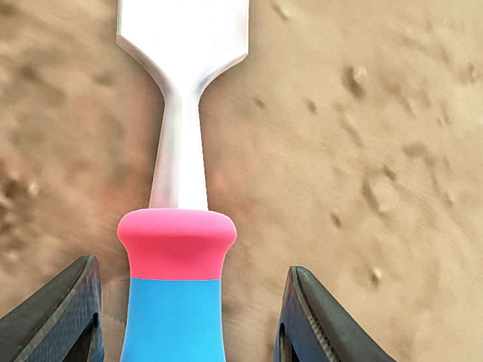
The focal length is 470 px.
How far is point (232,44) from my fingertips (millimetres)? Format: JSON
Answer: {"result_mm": 65}
